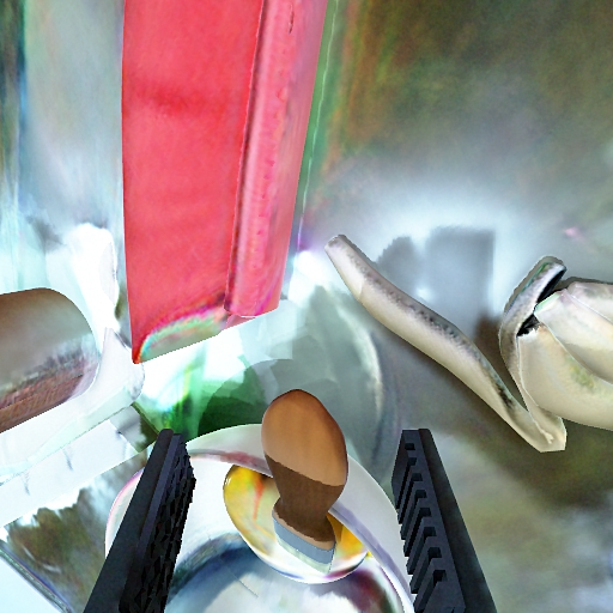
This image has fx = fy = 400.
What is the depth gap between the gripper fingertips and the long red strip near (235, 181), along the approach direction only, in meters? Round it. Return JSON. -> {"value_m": 0.11}
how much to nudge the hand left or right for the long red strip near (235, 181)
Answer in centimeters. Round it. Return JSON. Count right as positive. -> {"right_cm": -3}
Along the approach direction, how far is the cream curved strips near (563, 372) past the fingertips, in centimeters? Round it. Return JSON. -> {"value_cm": 5}
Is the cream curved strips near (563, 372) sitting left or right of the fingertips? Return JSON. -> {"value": "right"}
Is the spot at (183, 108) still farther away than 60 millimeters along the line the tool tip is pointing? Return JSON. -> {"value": true}
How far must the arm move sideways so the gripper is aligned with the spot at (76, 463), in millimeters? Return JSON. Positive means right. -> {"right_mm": -155}
